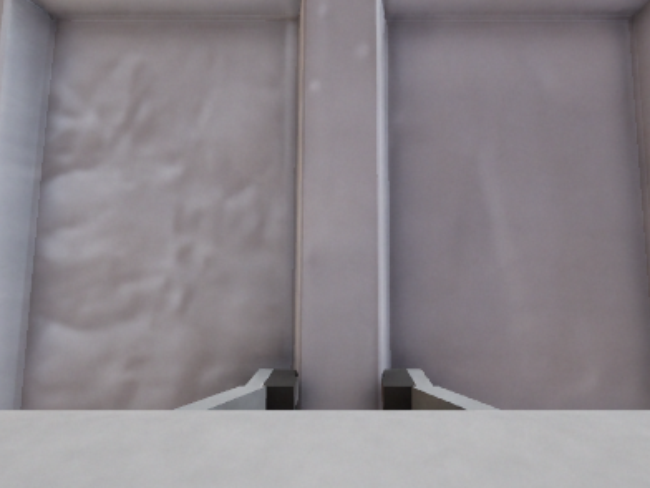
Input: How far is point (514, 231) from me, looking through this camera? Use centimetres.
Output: 10.7 centimetres
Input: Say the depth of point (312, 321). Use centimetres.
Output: 9.6 centimetres
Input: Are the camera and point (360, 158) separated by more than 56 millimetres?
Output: Yes
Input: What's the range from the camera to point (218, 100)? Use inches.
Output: 4.8 inches
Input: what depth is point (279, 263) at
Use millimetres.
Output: 113 millimetres
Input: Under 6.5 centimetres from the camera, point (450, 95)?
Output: No
